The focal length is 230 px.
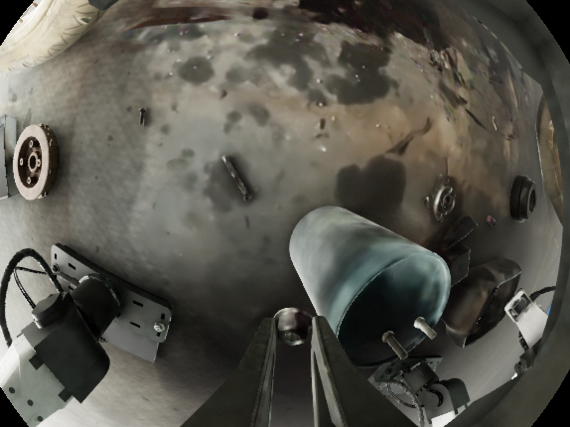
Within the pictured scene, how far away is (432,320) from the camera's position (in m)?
0.139

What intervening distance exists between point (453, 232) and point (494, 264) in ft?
0.626

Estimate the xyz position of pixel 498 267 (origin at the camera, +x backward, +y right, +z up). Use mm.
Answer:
(-302, 430, -106)

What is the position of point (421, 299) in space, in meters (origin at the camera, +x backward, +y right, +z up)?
(-0.130, 0.096, -0.059)

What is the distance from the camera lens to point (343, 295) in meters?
0.121

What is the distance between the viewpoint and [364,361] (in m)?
0.134

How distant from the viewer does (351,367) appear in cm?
5.6

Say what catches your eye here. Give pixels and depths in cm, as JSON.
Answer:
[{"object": "small nut", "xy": [289, 322], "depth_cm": 8.6}, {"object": "round metal disc", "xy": [38, 146], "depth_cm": 16.5}, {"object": "small bearing plate", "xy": [434, 201], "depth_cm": 27.7}]

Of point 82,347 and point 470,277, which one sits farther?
point 470,277

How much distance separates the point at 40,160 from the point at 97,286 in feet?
0.612

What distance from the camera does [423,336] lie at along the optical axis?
0.138 m

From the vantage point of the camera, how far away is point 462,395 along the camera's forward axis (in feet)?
0.712

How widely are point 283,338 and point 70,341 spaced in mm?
184

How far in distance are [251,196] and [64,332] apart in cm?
22.8

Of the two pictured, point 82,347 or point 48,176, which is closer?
point 82,347

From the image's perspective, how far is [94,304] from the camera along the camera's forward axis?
0.170 meters

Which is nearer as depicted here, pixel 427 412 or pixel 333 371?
pixel 333 371

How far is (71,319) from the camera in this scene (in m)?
0.114
